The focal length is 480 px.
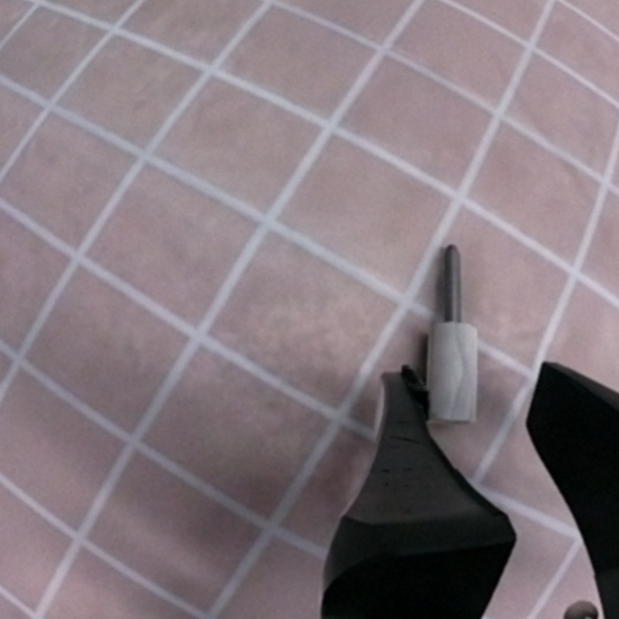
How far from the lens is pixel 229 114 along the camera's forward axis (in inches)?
5.85

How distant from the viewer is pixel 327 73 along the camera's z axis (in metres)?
0.152

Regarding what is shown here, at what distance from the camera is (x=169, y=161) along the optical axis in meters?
0.146

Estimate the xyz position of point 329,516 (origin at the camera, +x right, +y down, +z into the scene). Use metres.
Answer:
(0.006, 0.061, 0.133)

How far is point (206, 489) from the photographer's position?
133 millimetres

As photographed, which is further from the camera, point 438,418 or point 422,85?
point 422,85

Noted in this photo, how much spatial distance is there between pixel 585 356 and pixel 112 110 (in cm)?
18.1

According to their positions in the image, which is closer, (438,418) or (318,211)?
(438,418)

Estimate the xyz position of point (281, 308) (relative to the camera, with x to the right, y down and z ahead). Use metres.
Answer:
(-0.008, 0.000, 0.140)

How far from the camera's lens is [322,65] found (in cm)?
15.2

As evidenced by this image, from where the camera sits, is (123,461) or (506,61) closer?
(123,461)

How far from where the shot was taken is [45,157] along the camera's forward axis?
0.145 meters

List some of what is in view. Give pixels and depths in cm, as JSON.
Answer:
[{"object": "pin", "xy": [450, 335], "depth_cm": 12.7}]

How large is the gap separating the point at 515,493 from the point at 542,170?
4.26 inches

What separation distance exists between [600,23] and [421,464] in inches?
8.20

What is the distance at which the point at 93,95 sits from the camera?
0.149 metres

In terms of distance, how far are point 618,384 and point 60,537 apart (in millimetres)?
191

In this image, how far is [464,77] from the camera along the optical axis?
0.503 feet
